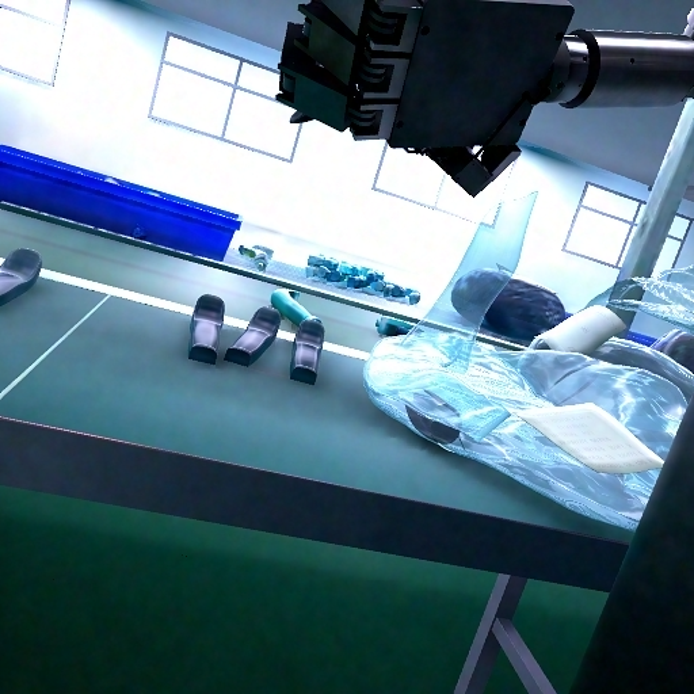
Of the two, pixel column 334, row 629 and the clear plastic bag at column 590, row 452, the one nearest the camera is the clear plastic bag at column 590, row 452.
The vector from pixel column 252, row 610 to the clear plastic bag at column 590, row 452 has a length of 125.8 cm.
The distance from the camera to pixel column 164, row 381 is 36.5 cm.
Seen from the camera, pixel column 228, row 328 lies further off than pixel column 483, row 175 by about 10.6 cm.
